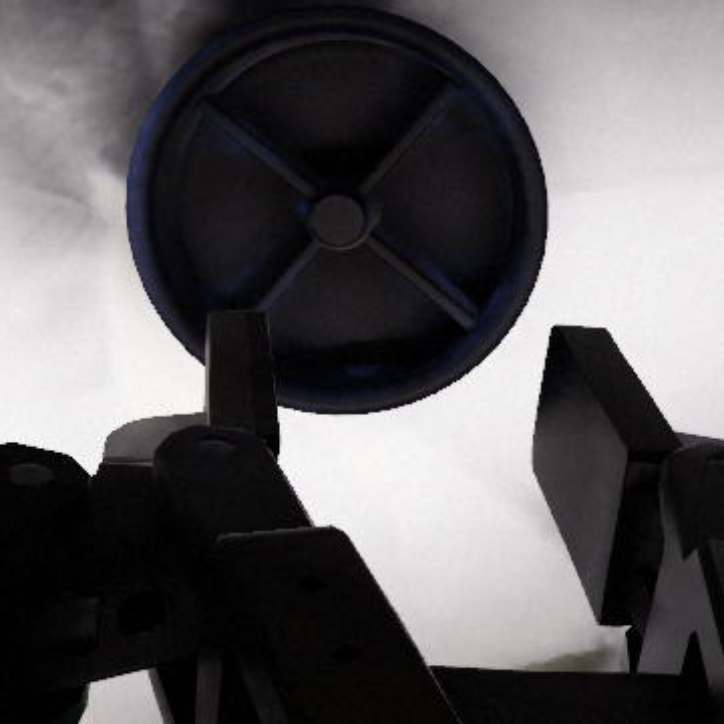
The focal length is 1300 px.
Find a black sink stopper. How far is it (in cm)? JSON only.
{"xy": [373, 137], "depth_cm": 26.3}
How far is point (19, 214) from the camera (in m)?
0.276
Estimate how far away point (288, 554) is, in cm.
10.4
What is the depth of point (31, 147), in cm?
27.2
